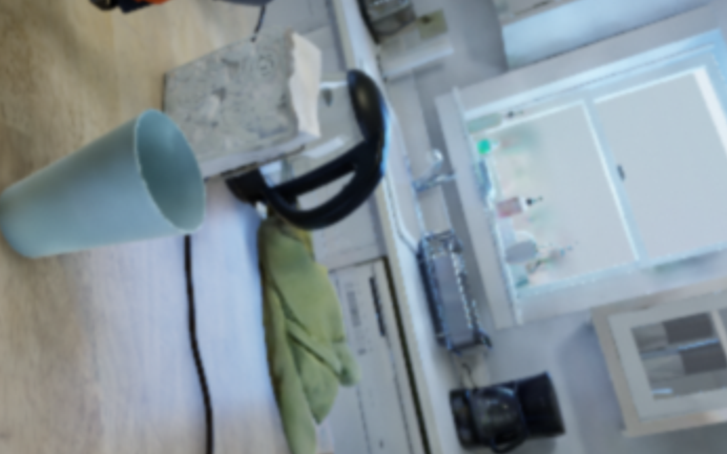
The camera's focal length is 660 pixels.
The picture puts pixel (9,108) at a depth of 49.6 centimeters.
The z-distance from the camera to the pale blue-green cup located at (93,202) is 42.1 centimeters.
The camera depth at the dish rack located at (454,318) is 209.7 centimeters.
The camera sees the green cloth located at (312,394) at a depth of 84.0 centimeters.
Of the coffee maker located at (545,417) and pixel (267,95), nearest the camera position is pixel (267,95).
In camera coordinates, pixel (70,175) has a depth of 42.7 centimeters.
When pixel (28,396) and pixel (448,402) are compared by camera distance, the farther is pixel (448,402).
